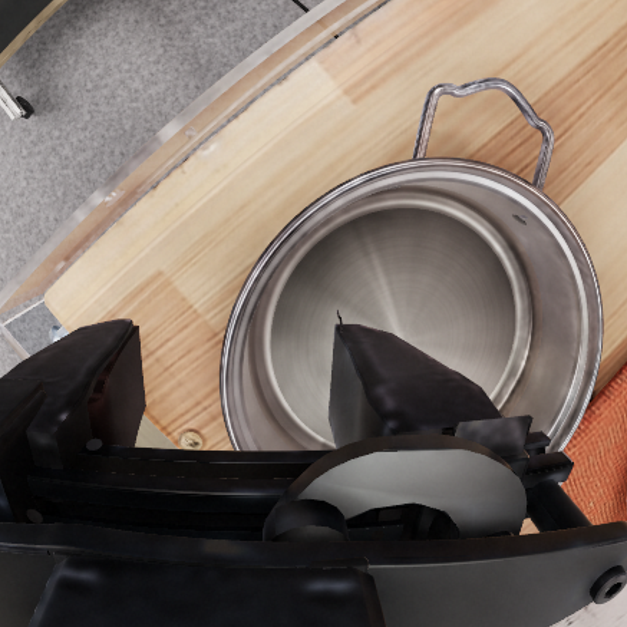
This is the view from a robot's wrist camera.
Q1. the depth at point (522,125)? Reply in plain English.
A1. 12.0 centimetres, roughly.

Q2. Let me know the depth of point (168,104). Reply in plain English.
A2. I'd estimate 63.8 centimetres.

Q3. What's the distance from my viewpoint to point (445,333)? Reply in plain English.
A3. Its depth is about 13.2 centimetres.

Q4. How far is point (170,66) from me, looking through this camera? Reply in plain English.
A4. It's 62.1 centimetres away.

Q5. What's the z-distance of point (3,594) from the camera? Reply in plain English.
A5. Depth: 3.3 centimetres.

Q6. Taking depth into account, what's the distance between point (522,125) and point (170,66)? Reply in plain English.
A6. Best guess: 66.5 centimetres.

Q7. Could you estimate how far point (468,327) is from the camera? Reply in plain English.
A7. Around 13.2 centimetres.

Q8. Point (462,291) is how far from the camera? Reply in plain English.
A8. Somewhere near 12.9 centimetres.

